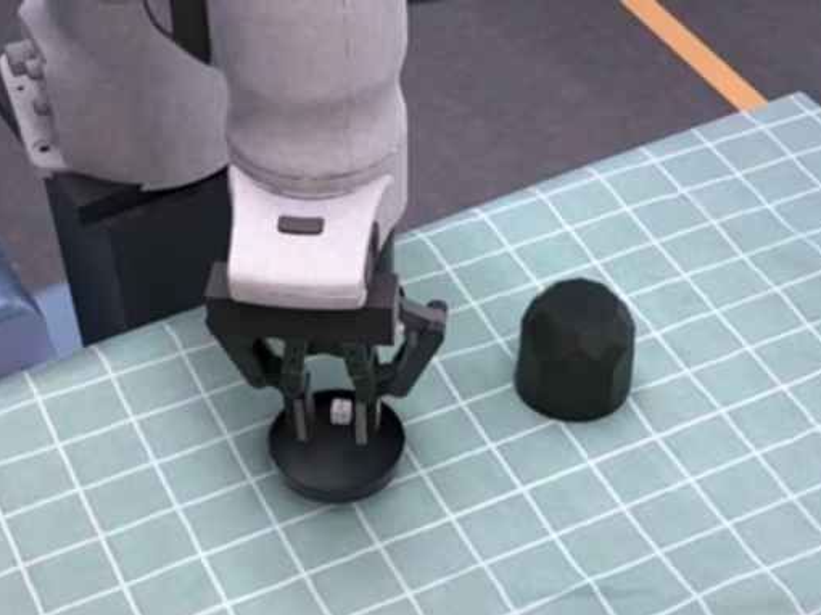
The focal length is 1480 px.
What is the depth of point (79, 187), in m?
1.04
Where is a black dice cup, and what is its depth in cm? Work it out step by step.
Location: (583, 319)
Endpoints: (565, 421), (587, 280)
Size in the image = sqrt((587 - 565)^2 + (421 - 280)^2) = 143 px
Physical size ≈ 8.8 cm
Distance from the camera = focal length * physical size / size in the image = 1480 * 8.8 / 143 = 91.1 cm
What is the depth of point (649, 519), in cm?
87.2
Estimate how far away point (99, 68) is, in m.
0.99
